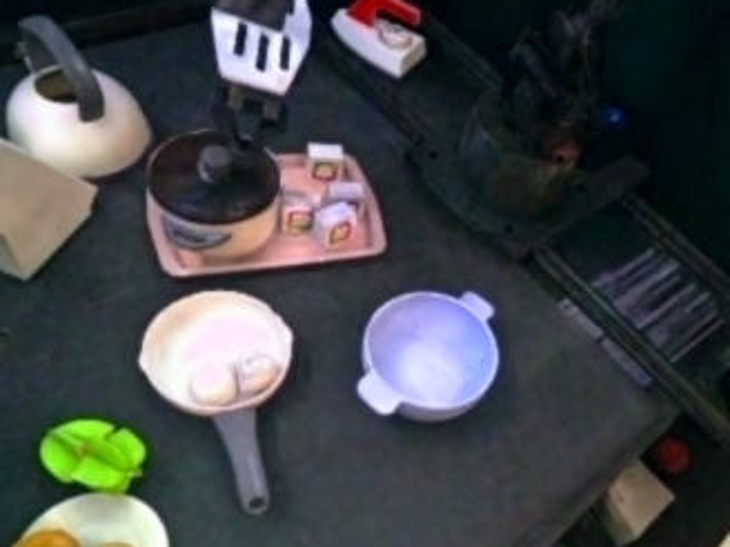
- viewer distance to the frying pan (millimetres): 535
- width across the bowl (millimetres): 123
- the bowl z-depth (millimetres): 601
